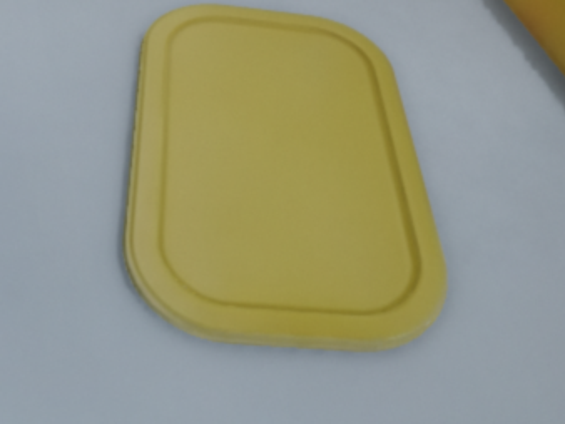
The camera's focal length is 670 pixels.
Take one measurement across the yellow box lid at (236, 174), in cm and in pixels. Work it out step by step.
True span ≈ 16.5 cm
Endpoints: (128, 165), (427, 192)
Apparent span = √((427 − 128)² + (192 − 165)²) = 300 px
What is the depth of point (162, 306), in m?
0.30
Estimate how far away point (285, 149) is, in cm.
37.9
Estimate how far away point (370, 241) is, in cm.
34.7
